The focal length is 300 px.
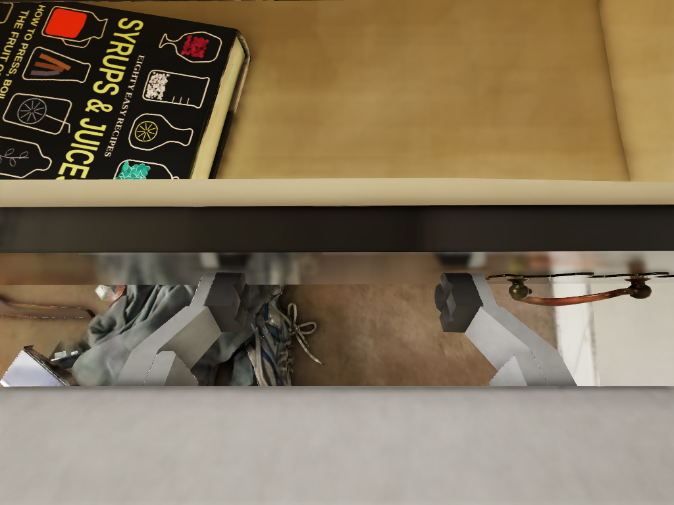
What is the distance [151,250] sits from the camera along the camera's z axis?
74 millimetres

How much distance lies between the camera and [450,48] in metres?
0.239

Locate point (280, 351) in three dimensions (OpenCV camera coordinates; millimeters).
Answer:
(-114, 202, 609)

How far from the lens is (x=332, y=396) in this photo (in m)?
0.074

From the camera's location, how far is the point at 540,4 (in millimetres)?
245

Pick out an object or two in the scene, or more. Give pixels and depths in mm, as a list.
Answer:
- wooden clothes hanger (43, 312): 688 mm
- sneaker (272, 323): 614 mm

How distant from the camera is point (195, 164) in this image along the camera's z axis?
0.195 metres

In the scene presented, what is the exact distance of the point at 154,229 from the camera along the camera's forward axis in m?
0.075

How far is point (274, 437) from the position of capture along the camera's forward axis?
0.067m

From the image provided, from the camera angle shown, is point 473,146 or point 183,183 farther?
point 473,146

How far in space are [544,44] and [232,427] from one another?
0.328 meters

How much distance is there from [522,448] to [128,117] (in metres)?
0.261

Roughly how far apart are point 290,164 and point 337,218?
164 millimetres

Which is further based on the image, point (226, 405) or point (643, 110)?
point (643, 110)

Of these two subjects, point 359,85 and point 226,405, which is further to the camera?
point 359,85

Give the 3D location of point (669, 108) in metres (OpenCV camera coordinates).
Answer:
(0.215, -0.093, 0.193)

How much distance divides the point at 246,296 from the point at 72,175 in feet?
0.547

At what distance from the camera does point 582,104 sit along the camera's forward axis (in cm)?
23.1
